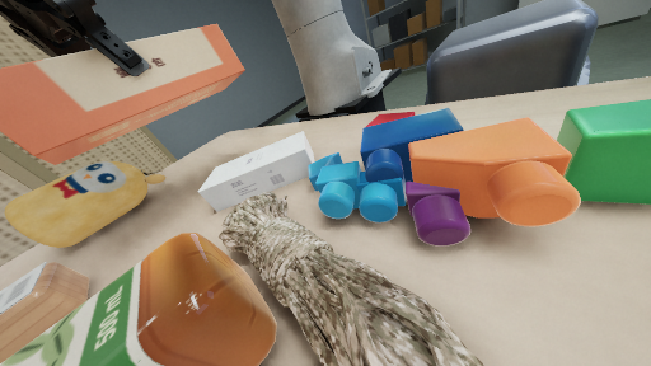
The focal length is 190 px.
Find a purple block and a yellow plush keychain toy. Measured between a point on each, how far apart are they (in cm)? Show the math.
Purple block: pixel (448, 217), depth ≈ 9.4 cm
Yellow plush keychain toy: pixel (90, 191), depth ≈ 30.5 cm
Gap across the image ≈ 43.3 cm
Depth gap = 30.5 − 9.4 = 21.1 cm
Distance = √(gap across the image² + depth gap²) = √(43.3² + 21.1²) = 48.2 cm
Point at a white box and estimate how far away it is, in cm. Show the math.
Location: (286, 169)
Edges: (202, 196), (312, 151)
Size in pixels = √((312 − 202)² + (196 − 151)²) = 119 px
True size ≈ 13.6 cm
Distance from the camera = focal length × true size ÷ size in pixels = 190 × 13.6 ÷ 119 = 21.7 cm
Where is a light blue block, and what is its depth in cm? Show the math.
Location: (385, 200)
Edges: (377, 222), (382, 180)
Size in pixels = √((382 − 377)² + (222 − 180)²) = 42 px
True size ≈ 2.9 cm
Distance from the camera = focal length × true size ÷ size in pixels = 190 × 2.9 ÷ 42 = 13.1 cm
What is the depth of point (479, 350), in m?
0.073
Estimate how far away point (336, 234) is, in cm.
14.1
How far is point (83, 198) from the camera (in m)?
0.299
